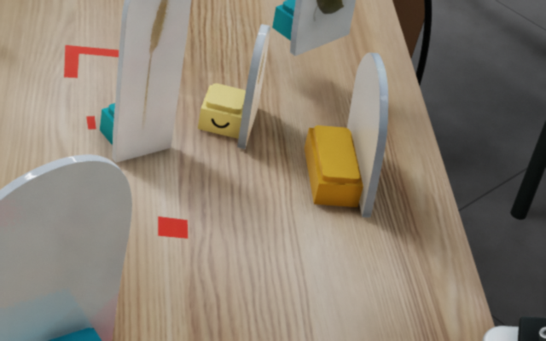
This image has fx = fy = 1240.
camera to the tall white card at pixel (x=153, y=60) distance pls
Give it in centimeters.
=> About 83.1 centimetres.
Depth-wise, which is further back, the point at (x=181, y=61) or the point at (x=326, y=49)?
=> The point at (x=326, y=49).
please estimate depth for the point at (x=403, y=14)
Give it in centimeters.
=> About 191.4 centimetres.
